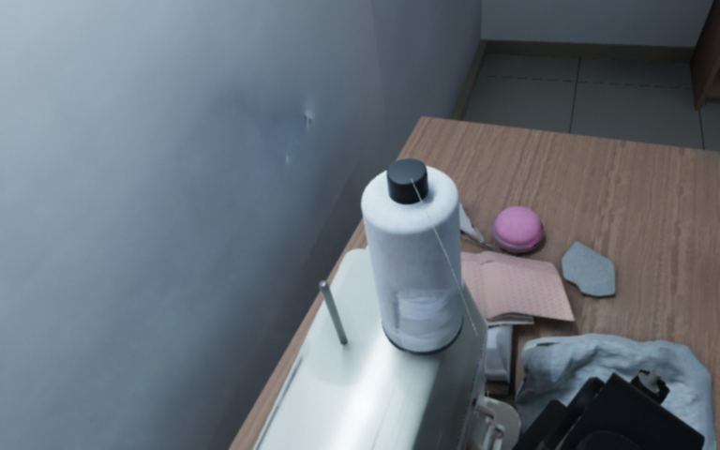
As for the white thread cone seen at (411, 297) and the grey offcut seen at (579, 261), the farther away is the grey offcut.
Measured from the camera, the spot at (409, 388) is 10.8 inches away.
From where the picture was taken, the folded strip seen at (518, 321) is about 21.4 inches away.
